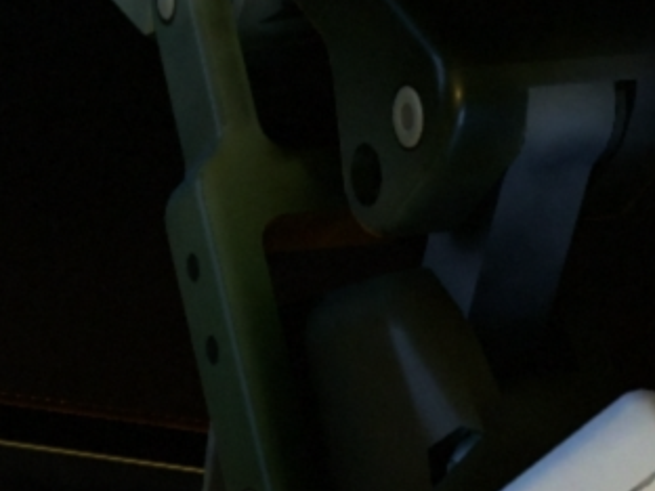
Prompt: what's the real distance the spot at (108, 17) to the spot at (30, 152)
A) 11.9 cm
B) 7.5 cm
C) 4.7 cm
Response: C)

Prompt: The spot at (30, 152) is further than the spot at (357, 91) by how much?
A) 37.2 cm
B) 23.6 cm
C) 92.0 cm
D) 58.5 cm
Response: B)

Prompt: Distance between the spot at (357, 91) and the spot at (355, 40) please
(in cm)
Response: 0.5 cm

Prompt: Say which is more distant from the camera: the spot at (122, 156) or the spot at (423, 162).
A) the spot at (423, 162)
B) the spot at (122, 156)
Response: B)

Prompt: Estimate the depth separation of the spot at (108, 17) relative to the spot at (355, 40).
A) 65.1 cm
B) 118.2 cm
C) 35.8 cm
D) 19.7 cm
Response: D)

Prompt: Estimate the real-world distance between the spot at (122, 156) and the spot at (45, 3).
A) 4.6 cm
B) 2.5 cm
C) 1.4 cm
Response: A)

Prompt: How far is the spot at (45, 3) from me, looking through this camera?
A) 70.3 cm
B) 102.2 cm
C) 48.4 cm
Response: C)

